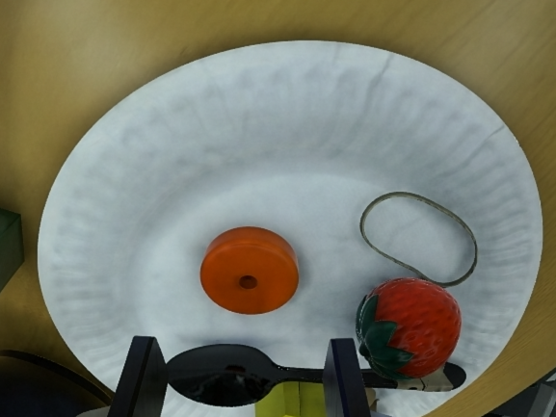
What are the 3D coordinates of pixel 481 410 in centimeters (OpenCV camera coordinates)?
(17.3, 16.4, 22.6)

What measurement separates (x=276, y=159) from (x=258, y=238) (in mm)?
27

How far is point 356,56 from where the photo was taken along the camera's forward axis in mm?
86

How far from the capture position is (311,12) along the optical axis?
9.5 cm

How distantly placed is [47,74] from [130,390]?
0.343 ft

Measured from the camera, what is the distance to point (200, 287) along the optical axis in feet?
0.463

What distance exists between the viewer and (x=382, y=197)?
0.120 m

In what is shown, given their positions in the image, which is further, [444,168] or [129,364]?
[444,168]

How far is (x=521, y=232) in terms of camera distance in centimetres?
12.2

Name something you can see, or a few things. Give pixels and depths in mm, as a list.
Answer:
- toy strawberry [424,326]: 110 mm
- thin ring [383,196]: 120 mm
- black spoon [258,374]: 142 mm
- orange disc [231,279]: 125 mm

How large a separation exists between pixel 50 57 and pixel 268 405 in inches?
7.35

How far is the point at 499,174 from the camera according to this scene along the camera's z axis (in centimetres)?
10.8

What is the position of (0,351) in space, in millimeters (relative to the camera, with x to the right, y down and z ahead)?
(-187, 92, 171)

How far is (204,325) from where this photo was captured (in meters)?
0.153

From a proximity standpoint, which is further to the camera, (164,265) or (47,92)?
(164,265)

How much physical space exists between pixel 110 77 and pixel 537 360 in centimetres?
30.5

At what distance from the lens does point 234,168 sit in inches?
4.58

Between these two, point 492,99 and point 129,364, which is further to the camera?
point 492,99
